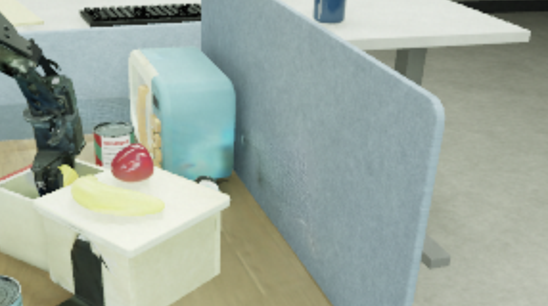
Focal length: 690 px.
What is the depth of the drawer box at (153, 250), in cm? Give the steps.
Real size ≈ 18.5 cm
Edges: (48, 254), (219, 248)
Apparent size = √((219 - 48)² + (254 - 248)²) = 171 px
Distance from the camera = focal length × real size / apparent size = 690 × 18.5 / 171 = 74.6 cm
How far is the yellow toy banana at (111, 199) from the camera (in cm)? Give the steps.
Real size ≈ 9.0 cm
Edges: (70, 186), (155, 214)
Apparent size = √((155 - 70)² + (214 - 186)²) = 89 px
Distance from the camera = focal length × real size / apparent size = 690 × 9.0 / 89 = 69.8 cm
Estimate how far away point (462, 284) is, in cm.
200.3
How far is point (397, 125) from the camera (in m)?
0.584
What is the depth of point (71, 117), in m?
0.748
